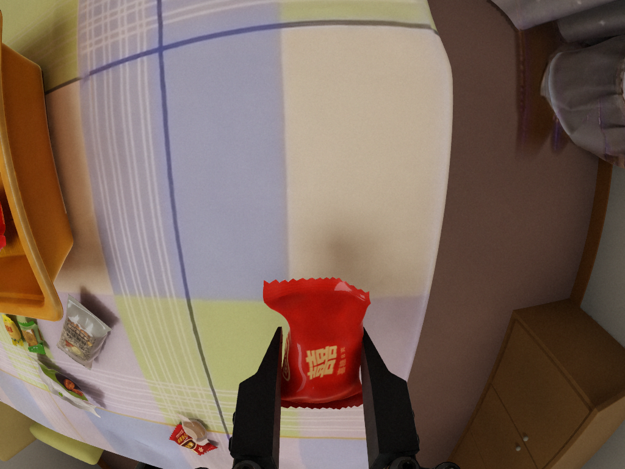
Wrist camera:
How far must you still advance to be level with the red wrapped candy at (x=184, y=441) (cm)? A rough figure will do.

~1 cm.

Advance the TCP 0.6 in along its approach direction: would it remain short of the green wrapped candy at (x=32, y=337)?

Yes.

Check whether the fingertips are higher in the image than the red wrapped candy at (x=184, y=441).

Yes.

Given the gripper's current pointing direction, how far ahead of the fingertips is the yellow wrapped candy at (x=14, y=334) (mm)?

~36 mm.

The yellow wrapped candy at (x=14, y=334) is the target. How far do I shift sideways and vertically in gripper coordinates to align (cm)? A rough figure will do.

35 cm left, 11 cm down.

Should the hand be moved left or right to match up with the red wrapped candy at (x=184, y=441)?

Left.

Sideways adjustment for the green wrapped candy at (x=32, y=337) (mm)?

303 mm left.

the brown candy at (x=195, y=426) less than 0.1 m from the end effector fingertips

No.

